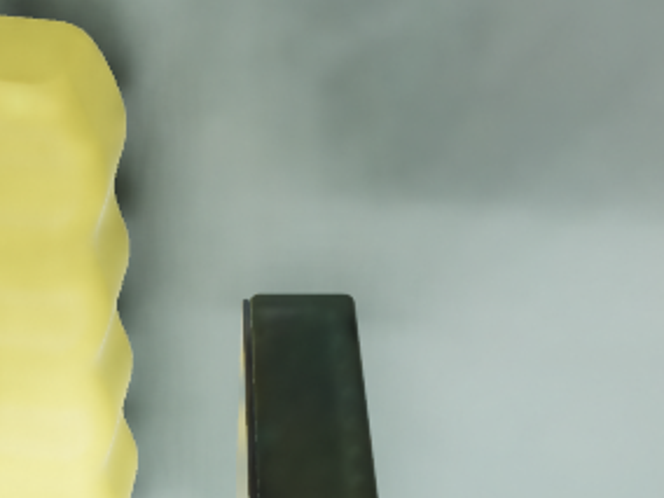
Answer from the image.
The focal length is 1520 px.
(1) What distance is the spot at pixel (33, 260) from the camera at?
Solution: 9.6 cm.
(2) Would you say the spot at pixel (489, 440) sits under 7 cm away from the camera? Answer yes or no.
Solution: No.
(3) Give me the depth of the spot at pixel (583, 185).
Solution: 10.2 cm.
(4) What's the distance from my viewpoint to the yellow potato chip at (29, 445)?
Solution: 10.7 cm.
